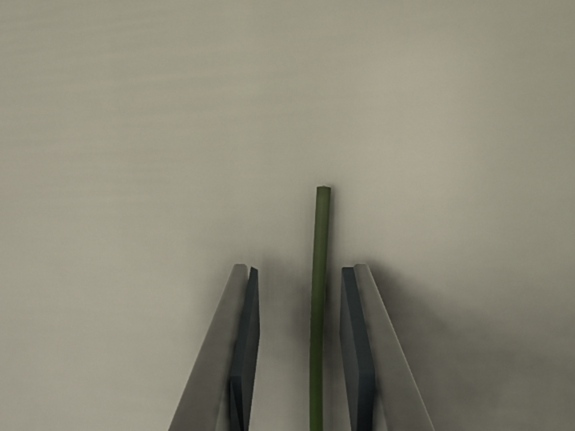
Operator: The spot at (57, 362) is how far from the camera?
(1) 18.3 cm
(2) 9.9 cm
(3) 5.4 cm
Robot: 1
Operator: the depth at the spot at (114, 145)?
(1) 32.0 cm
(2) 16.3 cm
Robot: 2
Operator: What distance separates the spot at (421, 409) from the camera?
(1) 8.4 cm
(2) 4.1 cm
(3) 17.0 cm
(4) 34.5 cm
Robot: 1
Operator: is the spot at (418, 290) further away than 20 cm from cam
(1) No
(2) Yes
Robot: 1
